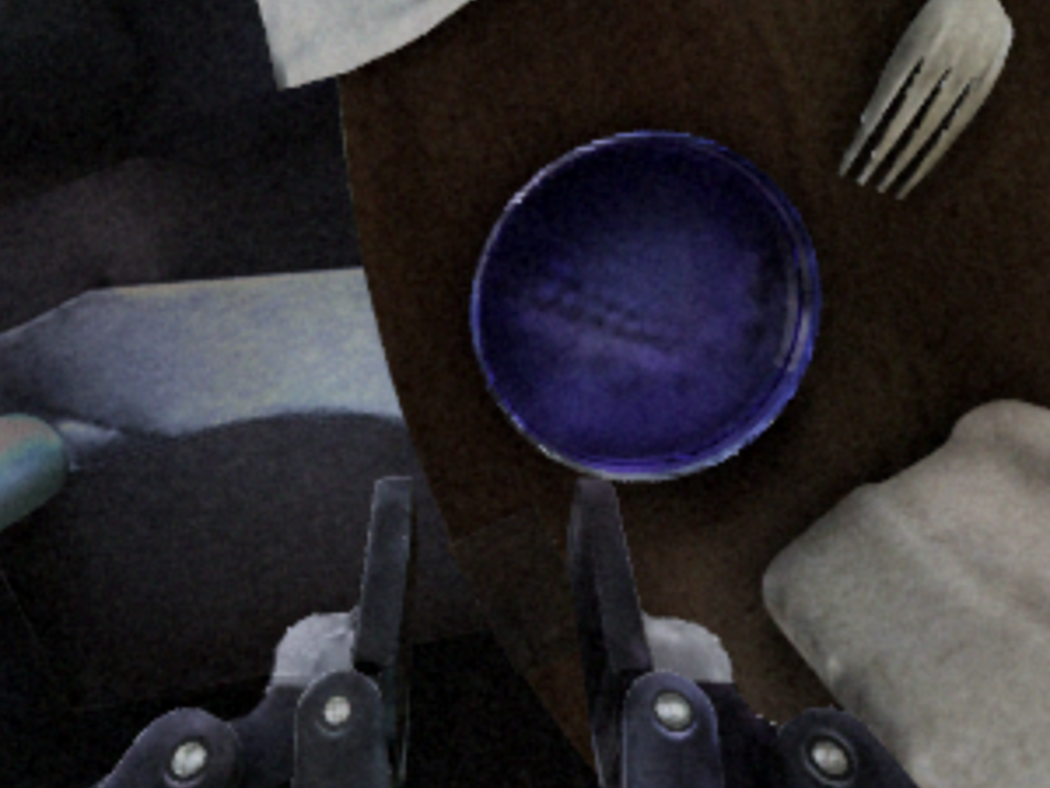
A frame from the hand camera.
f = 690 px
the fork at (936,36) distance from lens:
17.2 cm.
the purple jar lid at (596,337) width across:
9.2 cm.
